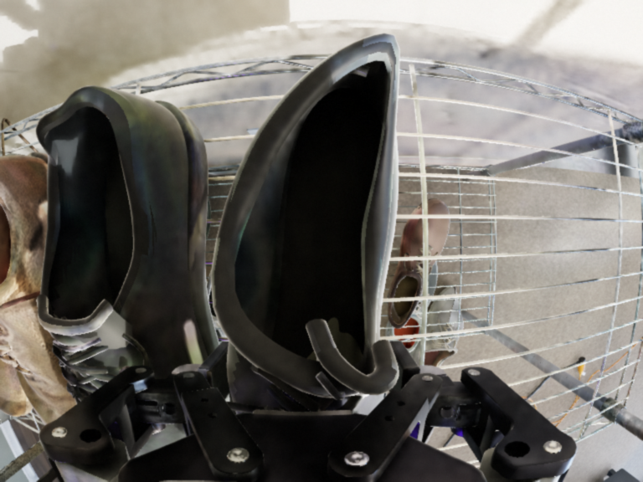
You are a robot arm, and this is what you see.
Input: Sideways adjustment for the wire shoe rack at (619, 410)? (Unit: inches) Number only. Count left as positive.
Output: -16.2
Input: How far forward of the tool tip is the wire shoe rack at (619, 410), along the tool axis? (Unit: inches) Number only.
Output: 2.4
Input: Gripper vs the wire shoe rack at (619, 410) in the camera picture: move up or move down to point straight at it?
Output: down
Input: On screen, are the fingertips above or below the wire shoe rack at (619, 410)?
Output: above
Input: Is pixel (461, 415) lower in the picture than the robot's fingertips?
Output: yes
